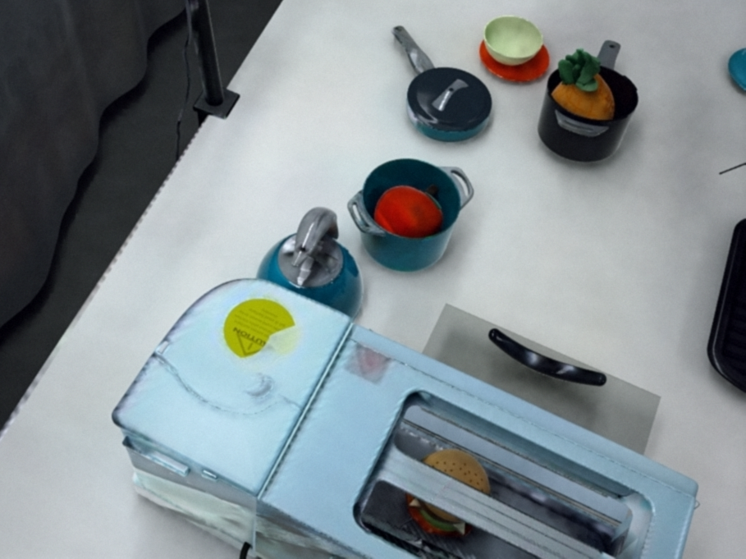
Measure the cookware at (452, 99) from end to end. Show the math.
True size ≈ 11.2 cm
Edges: (407, 99), (491, 99)
Apparent size = 491 − 407 = 84 px
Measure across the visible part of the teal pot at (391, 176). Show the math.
True size ≈ 13.2 cm
Edges: (377, 262), (429, 163)
Apparent size = √((429 − 377)² + (262 − 163)²) = 112 px
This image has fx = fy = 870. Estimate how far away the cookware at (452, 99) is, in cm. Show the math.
Depth = focal length × true size / apparent size = 870 × 11.2 / 84 = 116.0 cm
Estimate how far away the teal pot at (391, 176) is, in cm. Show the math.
Depth = focal length × true size / apparent size = 870 × 13.2 / 112 = 102.5 cm
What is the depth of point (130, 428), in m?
0.707
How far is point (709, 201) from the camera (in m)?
1.121
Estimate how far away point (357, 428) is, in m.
0.719
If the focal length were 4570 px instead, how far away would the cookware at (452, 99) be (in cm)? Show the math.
Depth = focal length × true size / apparent size = 4570 × 11.2 / 84 = 609.3 cm
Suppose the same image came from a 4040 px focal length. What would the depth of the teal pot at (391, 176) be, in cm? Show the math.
Depth = focal length × true size / apparent size = 4040 × 13.2 / 112 = 476.1 cm
